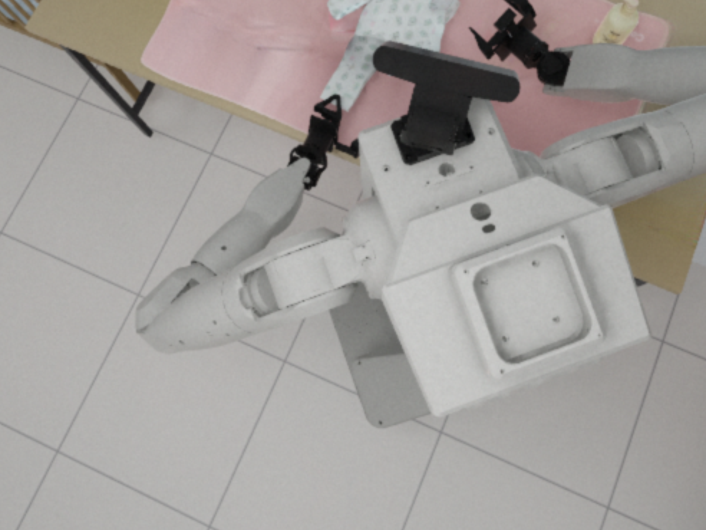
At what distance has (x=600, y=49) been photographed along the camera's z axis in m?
1.129

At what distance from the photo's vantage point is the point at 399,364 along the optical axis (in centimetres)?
171.2

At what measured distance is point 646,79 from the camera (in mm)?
1072

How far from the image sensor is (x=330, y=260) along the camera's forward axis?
0.829 metres

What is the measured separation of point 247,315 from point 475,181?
0.385 metres

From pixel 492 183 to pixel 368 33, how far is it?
88.9 cm

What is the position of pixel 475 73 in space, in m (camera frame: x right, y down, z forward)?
(0.141, -0.220, 0.685)

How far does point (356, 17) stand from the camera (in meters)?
1.582

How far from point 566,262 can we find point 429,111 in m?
0.237

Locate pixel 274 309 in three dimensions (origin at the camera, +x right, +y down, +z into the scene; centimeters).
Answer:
(-11.9, 6.7, 91.4)

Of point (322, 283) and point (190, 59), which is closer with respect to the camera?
point (322, 283)

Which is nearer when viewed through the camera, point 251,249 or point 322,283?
point 322,283

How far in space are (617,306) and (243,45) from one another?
1.253m

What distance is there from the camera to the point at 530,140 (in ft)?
4.912

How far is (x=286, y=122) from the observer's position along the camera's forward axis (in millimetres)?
1533

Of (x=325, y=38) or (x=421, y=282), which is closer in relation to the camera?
(x=421, y=282)

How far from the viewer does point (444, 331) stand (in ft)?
2.178
